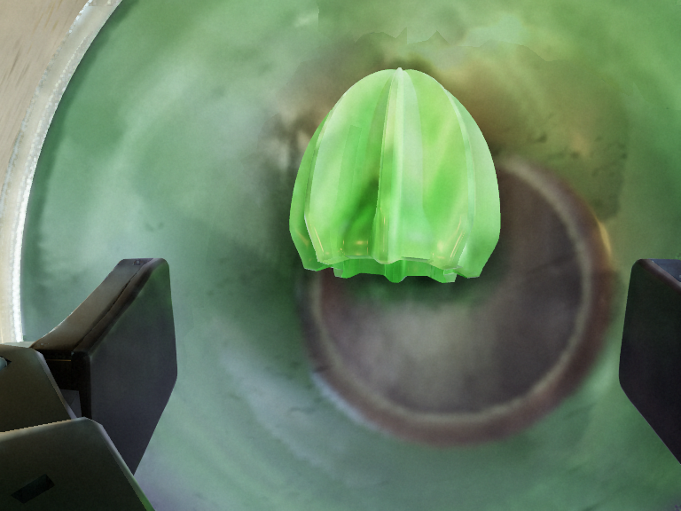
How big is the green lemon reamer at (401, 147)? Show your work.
True size ≈ 6.1 cm
Endpoints: (389, 281), (408, 70)
Apparent size = √((408 − 389)² + (281 − 70)²) = 212 px
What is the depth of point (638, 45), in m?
0.197
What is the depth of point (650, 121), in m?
0.203
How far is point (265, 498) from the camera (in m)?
0.198
